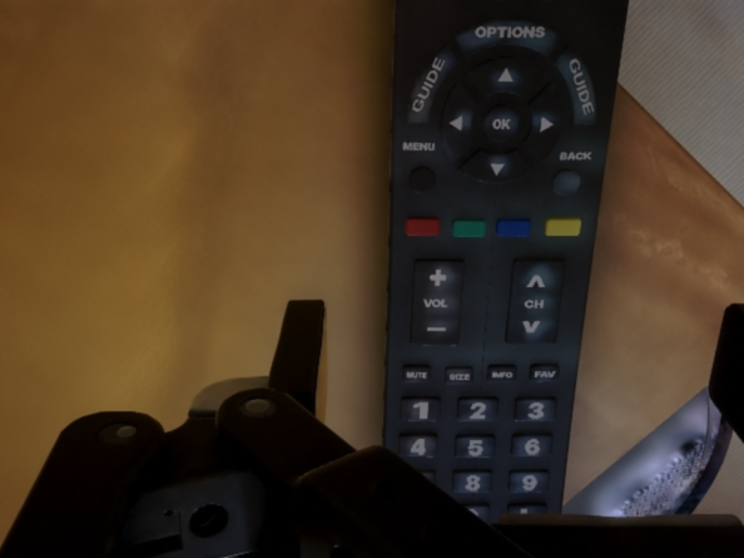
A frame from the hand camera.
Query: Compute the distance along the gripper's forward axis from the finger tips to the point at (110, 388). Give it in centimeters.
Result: 4 centimeters
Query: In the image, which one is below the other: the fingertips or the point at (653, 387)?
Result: The point at (653, 387)
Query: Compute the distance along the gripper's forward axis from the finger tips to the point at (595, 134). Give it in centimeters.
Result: 2 centimeters
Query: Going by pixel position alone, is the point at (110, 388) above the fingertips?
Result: No
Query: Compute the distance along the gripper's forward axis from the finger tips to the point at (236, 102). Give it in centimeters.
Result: 4 centimeters
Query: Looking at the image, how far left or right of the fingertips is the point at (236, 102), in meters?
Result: Left by 0.06 meters
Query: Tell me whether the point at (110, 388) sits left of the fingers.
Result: Yes
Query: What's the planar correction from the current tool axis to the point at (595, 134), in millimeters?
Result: Right by 18 millimeters; up by 35 millimeters
